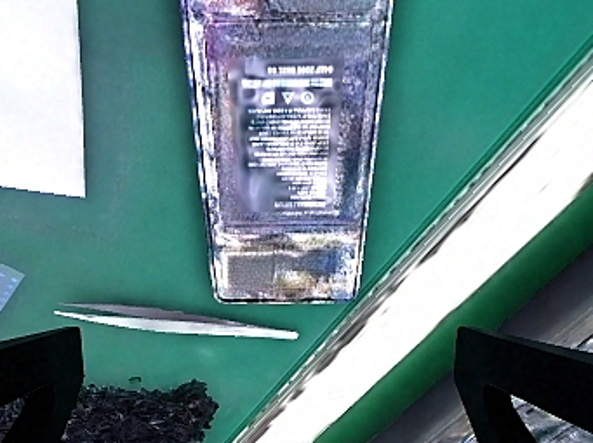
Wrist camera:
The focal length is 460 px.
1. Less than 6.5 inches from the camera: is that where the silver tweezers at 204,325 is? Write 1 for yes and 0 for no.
0
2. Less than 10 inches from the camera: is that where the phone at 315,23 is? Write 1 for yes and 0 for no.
1
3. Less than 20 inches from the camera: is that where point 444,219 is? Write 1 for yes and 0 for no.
1
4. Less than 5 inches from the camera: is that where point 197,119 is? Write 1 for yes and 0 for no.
0
